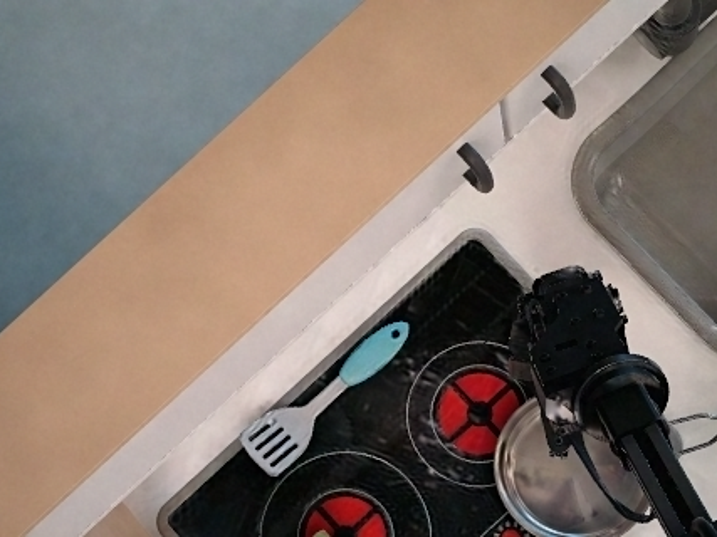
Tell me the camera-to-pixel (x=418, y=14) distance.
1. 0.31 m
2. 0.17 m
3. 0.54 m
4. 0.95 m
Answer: 4
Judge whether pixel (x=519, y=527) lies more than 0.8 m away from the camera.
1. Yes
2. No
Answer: 1
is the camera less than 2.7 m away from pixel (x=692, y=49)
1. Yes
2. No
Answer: 1
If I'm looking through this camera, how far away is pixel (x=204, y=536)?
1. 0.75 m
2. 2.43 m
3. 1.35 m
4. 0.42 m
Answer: 3
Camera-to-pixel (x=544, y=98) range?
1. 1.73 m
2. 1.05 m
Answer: 2
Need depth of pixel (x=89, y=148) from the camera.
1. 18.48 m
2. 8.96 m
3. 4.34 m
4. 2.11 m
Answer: 4
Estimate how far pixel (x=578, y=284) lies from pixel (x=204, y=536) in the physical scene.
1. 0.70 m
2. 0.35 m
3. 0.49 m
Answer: 2
